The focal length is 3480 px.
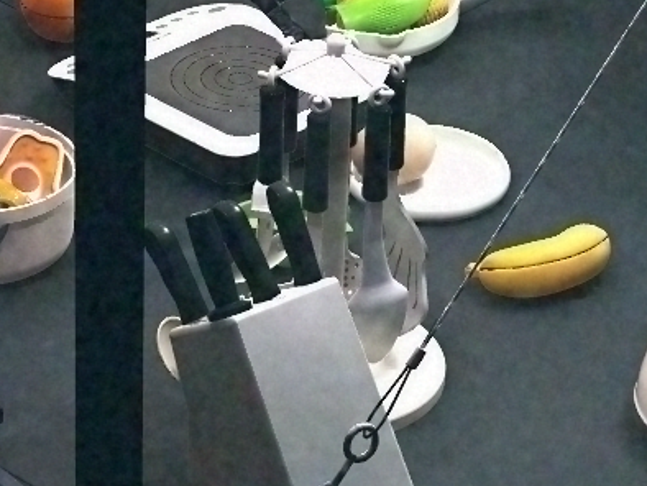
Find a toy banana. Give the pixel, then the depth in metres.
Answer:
(570, 265), 2.022 metres

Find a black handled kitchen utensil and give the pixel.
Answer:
[317, 153]

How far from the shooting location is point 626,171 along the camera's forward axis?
216.9 centimetres

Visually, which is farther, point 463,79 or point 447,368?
point 463,79

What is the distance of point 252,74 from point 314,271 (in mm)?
423

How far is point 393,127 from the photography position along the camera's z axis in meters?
1.887

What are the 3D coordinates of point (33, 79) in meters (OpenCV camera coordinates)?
(-0.187, -0.105, 2.247)

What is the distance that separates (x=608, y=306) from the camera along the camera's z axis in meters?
2.030

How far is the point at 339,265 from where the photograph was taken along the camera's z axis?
191.3 centimetres

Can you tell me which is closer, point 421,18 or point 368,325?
point 368,325

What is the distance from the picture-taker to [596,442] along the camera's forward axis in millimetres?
1907

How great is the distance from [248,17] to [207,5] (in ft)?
0.139

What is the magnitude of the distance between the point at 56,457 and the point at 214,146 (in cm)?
29.9

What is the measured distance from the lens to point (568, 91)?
2.259 meters

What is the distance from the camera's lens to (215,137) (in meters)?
2.119

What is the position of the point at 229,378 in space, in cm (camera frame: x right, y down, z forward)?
(-4.8, 6.9, 176.4)

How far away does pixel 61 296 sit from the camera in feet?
6.626

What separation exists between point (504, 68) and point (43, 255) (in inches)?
15.84
